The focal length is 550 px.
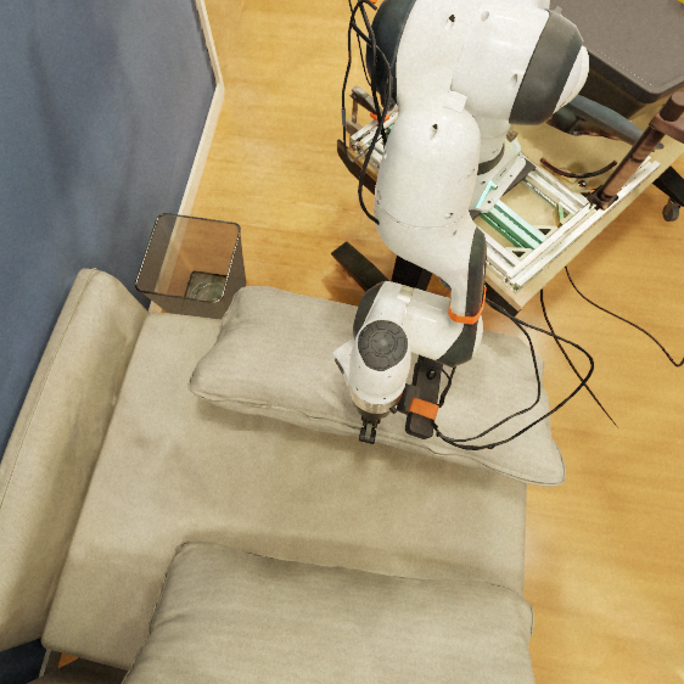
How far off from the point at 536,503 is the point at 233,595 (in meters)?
1.02

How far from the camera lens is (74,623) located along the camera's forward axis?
117.2 cm

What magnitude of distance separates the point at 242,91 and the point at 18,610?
1.94 m

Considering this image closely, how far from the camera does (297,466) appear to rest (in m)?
1.28

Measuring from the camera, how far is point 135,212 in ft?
5.25

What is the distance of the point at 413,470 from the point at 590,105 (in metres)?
0.83

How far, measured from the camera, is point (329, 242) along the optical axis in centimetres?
198.0

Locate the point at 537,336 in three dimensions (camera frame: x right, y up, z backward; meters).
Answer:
(0.630, 0.023, -1.876)

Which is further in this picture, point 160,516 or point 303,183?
point 303,183

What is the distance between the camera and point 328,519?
125.0cm

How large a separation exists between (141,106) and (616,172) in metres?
1.25

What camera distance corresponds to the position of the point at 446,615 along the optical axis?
1039 millimetres

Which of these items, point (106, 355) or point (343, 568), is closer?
point (343, 568)

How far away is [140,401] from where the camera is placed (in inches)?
52.40

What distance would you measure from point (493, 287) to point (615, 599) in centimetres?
102.9

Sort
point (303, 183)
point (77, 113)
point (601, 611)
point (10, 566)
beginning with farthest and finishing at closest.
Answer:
point (303, 183) > point (601, 611) > point (77, 113) > point (10, 566)

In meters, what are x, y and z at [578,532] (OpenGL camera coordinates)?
(0.663, -0.534, -1.686)

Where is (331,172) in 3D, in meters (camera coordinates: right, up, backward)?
(-0.042, 0.651, -2.080)

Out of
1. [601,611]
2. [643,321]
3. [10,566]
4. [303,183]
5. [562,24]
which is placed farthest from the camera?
[303,183]

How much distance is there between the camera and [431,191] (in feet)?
1.89

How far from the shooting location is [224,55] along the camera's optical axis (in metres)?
2.27

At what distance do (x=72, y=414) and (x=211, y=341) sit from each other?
1.207 feet

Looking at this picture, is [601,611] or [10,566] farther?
[601,611]
